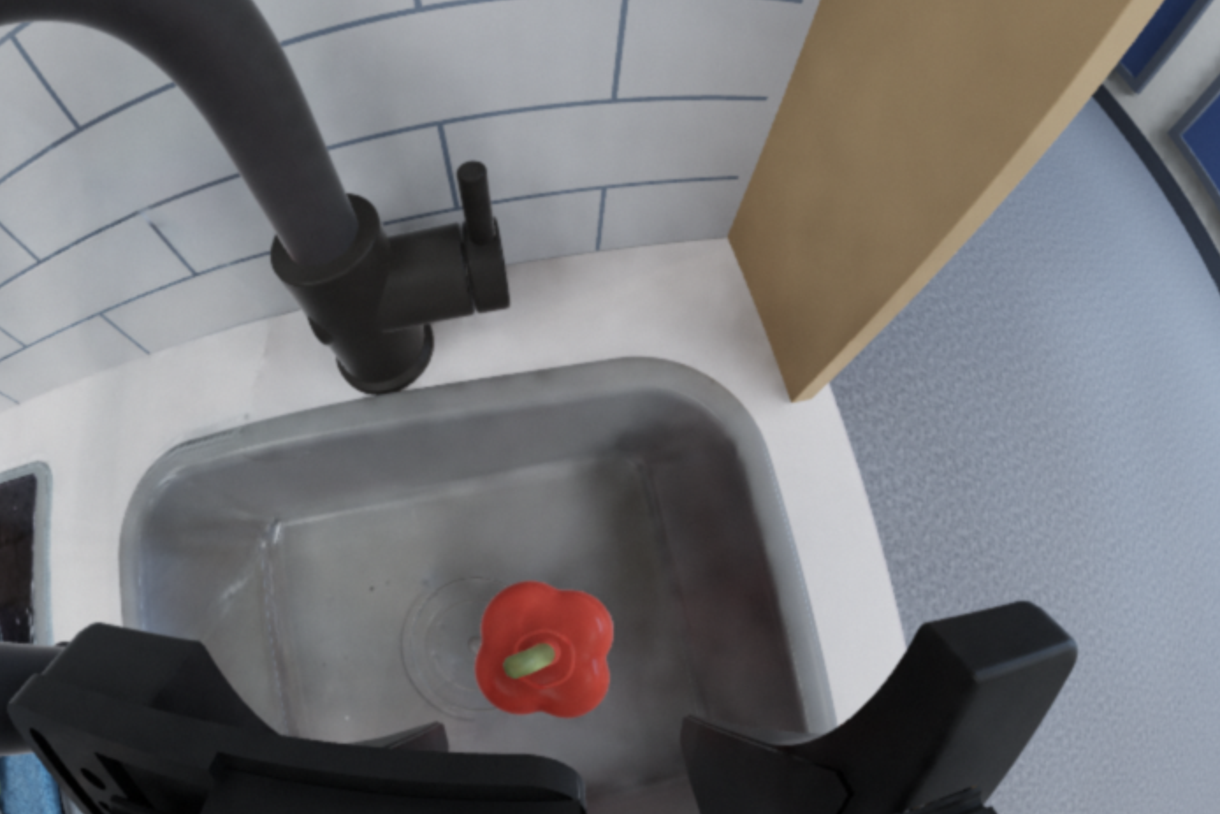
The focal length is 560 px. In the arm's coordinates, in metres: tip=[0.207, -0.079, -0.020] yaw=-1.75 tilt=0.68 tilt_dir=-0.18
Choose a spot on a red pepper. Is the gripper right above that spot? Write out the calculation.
Red pepper: at (552, 653)
Spot straight below the gripper: (562, 699)
Offset right in the image ≈ -0.002 m
Offset up in the image ≈ 0.023 m
Image right, in the arm's axes = (cos(yaw), sin(yaw)) = (cos(-1.75), sin(-1.75)) = (-0.178, -0.984)
Image up, in the arm's axes = (-sin(yaw), cos(yaw)) = (0.984, -0.178)
Move = offset right × image right + offset up × image up = -0.002 × (-0.178, -0.984) + 0.023 × (0.984, -0.178) = (0.023, -0.002) m
Target = tip + move = (0.207, -0.079) + (0.023, -0.002) = (0.230, -0.081) m
Length of the move = √(0.023² + (-0.002)²) = 0.023 m
Lined up (within 0.02 m)? 0.023 ≥ 0.02, so no
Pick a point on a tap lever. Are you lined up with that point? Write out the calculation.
Tap lever: at (480, 280)
Spot straight below the gripper: (562, 699)
Offset right in the image ≈ -0.020 m
Offset up in the image ≈ 0.123 m
Image right, in the arm's axes = (cos(yaw), sin(yaw)) = (cos(-1.75), sin(-1.75)) = (-0.178, -0.984)
Image up, in the arm's axes = (-sin(yaw), cos(yaw)) = (0.984, -0.178)
Move = offset right × image right + offset up × image up = -0.020 × (-0.178, -0.984) + 0.123 × (0.984, -0.178) = (0.125, -0.002) m
Target = tip + move = (0.207, -0.079) + (0.125, -0.002) = (0.332, -0.081) m
Length of the move = √(0.125² + (-0.002)²) = 0.125 m
Lined up (within 0.02 m)? 0.125 ≥ 0.02, so no
